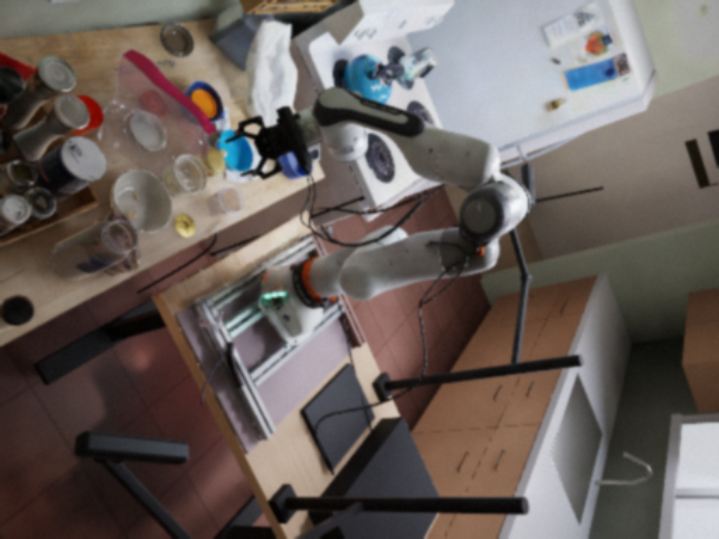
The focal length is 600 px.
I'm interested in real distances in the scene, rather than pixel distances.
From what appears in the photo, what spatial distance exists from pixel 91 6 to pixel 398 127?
68.6 cm

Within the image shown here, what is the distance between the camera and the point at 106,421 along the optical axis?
2.109 m

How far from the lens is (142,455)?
87.5 centimetres

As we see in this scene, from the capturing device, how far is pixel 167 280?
2.442m

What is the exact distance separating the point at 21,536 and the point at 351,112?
1.623m

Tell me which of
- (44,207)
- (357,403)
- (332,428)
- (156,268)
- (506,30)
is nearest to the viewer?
(44,207)

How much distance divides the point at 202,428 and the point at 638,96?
2.238 meters

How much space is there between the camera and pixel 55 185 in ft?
3.695

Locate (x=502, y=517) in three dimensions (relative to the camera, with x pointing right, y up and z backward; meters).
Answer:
(0.576, -1.002, -2.424)

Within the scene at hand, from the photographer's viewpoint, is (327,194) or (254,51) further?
(327,194)

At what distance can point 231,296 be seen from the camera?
1.509 m

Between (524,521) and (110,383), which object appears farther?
(524,521)

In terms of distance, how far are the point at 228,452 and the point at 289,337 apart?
43.34 inches

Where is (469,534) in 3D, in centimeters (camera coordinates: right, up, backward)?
(44.4, -106.6, -241.6)

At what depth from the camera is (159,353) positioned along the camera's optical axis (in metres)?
2.337

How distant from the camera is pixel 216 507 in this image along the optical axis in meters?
2.384

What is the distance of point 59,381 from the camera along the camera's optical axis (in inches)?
79.34

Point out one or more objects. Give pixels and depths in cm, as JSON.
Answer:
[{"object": "pink plastic bag", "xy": [141, 90], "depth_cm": 135.6}, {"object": "large clear jar", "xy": [76, 256], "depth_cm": 110.6}]
